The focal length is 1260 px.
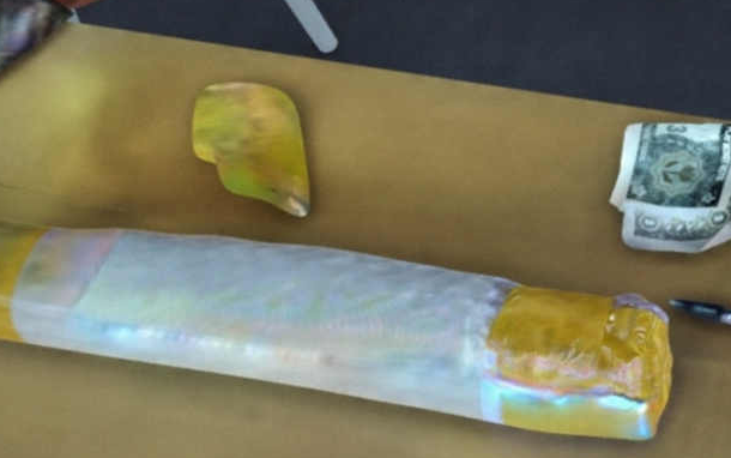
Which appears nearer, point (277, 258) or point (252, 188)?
point (277, 258)

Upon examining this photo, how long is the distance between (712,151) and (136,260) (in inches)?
13.13

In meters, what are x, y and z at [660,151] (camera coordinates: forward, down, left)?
(0.730, -0.045, -0.172)

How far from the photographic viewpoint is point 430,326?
62.7 centimetres

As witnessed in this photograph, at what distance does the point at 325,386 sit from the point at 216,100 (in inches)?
9.81

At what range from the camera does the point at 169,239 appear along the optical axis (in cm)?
69.9

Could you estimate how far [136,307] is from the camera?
0.676 m

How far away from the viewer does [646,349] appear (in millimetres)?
598

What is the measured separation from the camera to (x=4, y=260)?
2.328 feet

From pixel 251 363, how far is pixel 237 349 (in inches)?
0.41

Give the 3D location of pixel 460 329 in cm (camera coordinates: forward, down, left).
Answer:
(62.3, 5.0, -4.7)

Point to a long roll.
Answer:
(165, 307)

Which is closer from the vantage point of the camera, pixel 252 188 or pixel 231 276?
pixel 231 276

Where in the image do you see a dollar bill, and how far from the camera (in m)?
(678,181), 0.716 m

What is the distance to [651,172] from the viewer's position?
28.50 inches

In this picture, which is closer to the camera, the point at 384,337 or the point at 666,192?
the point at 384,337

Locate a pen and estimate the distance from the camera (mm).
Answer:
(716, 314), 662 mm

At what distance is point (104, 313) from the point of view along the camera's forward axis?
0.680 m

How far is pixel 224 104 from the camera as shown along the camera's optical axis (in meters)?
0.819

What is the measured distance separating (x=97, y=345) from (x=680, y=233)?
1.075 feet
